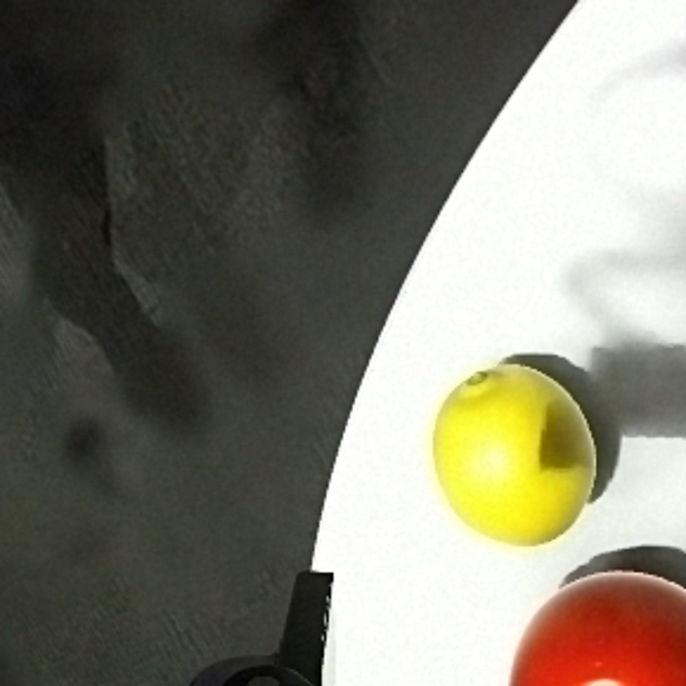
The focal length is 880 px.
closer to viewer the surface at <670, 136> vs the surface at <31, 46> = surface at <670, 136>
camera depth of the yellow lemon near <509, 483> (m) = 0.265
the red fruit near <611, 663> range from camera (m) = 0.254
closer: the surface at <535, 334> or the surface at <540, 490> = surface at <540, 490>
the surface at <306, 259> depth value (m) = 1.146
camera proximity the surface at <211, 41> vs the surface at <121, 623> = surface at <211, 41>
